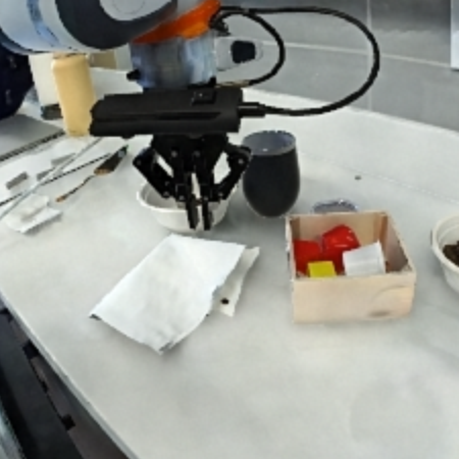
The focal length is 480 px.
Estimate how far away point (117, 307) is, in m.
0.543
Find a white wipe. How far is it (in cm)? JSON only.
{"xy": [139, 302], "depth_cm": 54.6}
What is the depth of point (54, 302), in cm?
59.8
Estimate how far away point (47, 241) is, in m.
0.736
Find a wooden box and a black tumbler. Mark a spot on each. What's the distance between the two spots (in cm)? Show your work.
Wooden box: at (388, 300), depth ≈ 47.3 cm
Black tumbler: at (280, 164), depth ≈ 64.3 cm
Difference across the image ≈ 18.6 cm
Depth difference = 64.3 - 47.3 = 17.0 cm
Distance = √(difference across the image² + depth difference²) = √(18.6² + 17.0²) = 25.2 cm
